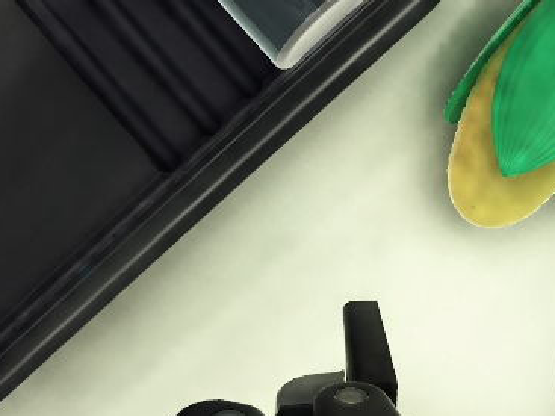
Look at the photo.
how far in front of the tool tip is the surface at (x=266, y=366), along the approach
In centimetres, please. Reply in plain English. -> Ignoring sideways offset, the surface at (x=266, y=366) is ahead of the fingertips along the gripper's axis by 9.4 centimetres.
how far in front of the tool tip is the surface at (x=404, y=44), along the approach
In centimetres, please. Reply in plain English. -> Ignoring sideways offset, the surface at (x=404, y=44) is ahead of the fingertips along the gripper's axis by 11.8 centimetres.
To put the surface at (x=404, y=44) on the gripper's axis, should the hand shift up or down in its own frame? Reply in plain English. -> For pointing at the surface at (x=404, y=44), the required vertical shift in the gripper's own frame is up.
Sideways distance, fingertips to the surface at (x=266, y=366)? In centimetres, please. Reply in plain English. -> The arm's lateral step to align the jaws with the surface at (x=266, y=366) is 4.5 centimetres left.
